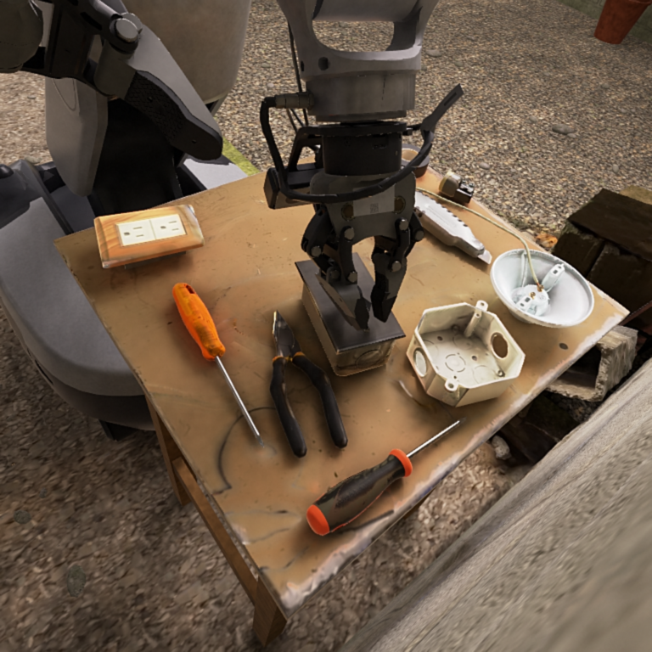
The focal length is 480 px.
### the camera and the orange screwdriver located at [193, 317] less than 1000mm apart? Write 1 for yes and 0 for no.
1

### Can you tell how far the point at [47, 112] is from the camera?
799mm

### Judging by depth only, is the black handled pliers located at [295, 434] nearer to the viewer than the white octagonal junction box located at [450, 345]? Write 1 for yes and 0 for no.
1

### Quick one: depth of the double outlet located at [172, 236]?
487mm

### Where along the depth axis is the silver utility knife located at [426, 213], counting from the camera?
585mm

